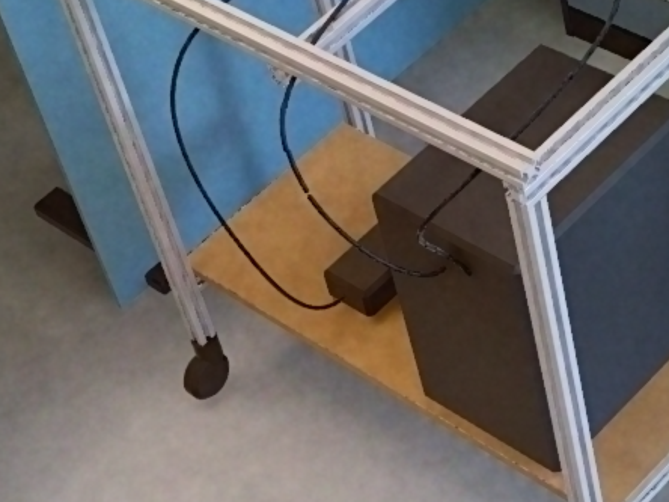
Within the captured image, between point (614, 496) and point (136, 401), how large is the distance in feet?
2.01

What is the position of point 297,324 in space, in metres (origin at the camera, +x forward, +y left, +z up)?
(1.931, 0.035, -0.070)

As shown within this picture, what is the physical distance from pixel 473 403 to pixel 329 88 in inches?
14.84

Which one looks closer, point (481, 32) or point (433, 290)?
point (433, 290)

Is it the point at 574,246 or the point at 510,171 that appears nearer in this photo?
the point at 510,171

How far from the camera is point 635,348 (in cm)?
174.8

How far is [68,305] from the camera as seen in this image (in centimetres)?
226.0

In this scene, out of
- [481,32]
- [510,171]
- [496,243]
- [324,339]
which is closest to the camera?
[510,171]

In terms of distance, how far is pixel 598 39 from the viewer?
1.52 metres

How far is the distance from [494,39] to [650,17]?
225mm

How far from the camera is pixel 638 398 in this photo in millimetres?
1787

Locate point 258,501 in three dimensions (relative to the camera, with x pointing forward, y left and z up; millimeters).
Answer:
(2015, 75, -247)

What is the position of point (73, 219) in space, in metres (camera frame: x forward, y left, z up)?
(2.326, 0.299, 0.036)

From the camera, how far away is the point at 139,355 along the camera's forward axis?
2185 millimetres

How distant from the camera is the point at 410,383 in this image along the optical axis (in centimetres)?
185.2

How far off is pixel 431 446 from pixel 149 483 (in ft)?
0.95

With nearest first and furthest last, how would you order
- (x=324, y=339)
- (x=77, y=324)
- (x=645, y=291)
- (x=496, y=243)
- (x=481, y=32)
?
(x=496, y=243), (x=645, y=291), (x=324, y=339), (x=77, y=324), (x=481, y=32)

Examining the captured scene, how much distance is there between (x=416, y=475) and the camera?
199.7cm

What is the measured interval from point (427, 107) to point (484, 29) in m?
1.00

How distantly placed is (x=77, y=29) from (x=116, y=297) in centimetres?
50.2

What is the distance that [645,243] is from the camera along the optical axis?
5.534 feet

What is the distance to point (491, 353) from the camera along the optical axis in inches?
66.11

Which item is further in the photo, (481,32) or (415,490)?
(481,32)
